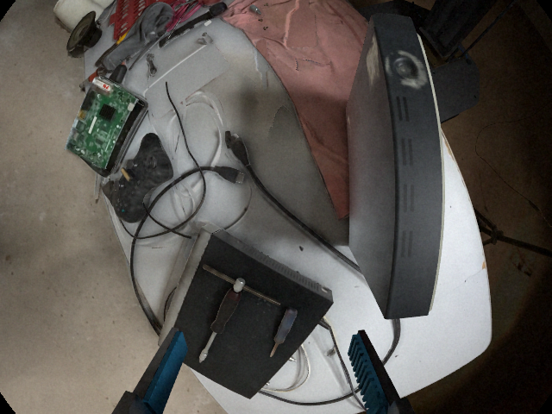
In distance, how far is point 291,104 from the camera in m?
0.32

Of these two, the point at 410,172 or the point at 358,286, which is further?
the point at 358,286

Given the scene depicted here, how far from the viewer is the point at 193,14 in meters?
0.34

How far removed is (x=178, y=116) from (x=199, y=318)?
0.33 meters

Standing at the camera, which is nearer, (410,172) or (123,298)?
(410,172)

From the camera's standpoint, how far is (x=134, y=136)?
37.2cm

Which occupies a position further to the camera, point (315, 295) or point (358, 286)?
point (358, 286)

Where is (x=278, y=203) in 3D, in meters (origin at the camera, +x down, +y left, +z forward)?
(-0.004, -0.003, 0.322)

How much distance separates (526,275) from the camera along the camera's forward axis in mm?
830

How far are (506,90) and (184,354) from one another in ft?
6.20

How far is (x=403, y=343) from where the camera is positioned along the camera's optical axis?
0.993 ft

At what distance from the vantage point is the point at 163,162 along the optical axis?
32.4 cm

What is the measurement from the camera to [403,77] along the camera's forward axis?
10.7 cm

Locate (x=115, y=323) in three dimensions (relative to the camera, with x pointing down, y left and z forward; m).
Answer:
(0.227, 0.315, 0.331)

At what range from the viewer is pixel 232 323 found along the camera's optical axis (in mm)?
300

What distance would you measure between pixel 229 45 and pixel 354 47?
0.21 meters

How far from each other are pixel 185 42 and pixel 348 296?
0.54 m

